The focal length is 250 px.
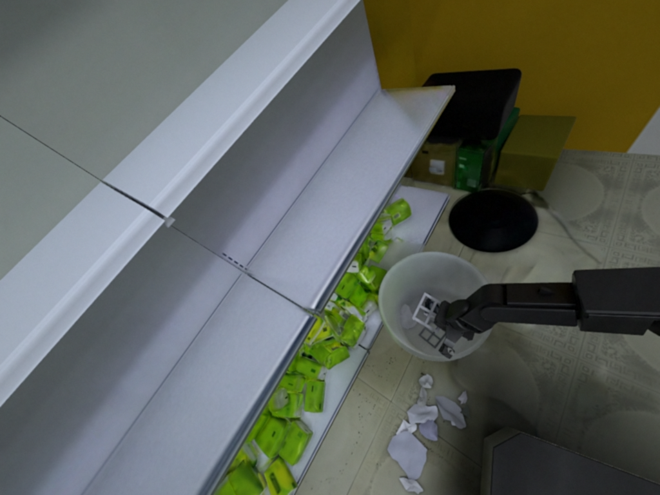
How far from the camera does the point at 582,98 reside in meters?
1.107

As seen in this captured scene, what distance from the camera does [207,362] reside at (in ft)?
2.190

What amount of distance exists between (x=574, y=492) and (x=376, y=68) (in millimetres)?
1390

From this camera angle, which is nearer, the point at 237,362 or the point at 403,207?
the point at 237,362

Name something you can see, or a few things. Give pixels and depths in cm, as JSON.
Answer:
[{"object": "green block", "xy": [351, 327], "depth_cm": 102.2}, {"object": "large white scrap", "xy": [414, 463], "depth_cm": 92.2}, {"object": "light grey plastic grid", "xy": [430, 312], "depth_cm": 76.3}, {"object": "black round disc", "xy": [490, 220], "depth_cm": 119.1}, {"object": "flat grey scrap", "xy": [449, 412], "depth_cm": 95.3}]

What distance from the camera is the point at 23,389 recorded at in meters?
0.457

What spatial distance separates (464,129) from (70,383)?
1.592 meters

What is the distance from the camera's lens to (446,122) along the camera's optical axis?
1207 millimetres

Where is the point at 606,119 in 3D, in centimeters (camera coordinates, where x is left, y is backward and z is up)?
(-125.6, -112.7, 58.2)

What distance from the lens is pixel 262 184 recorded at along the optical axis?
721 millimetres

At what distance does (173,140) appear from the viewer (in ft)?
1.373

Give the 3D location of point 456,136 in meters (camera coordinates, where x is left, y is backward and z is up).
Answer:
(-0.630, -1.232, 0.553)

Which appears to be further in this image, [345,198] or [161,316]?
[345,198]

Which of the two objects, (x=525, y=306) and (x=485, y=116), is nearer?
(x=525, y=306)

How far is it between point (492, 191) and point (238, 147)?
4.173 ft

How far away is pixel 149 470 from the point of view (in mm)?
578

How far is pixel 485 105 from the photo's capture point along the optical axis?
1.053m

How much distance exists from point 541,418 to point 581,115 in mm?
1328
